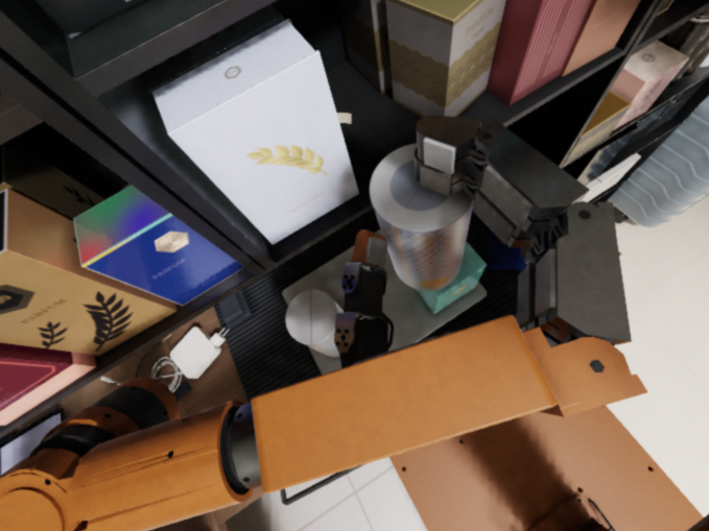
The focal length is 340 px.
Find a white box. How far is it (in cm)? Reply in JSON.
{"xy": [244, 103], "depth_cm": 25.5}
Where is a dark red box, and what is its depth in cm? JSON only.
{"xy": [32, 397], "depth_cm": 36.9}
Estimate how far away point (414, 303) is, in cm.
67.6
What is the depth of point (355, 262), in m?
0.306
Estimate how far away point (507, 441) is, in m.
0.924
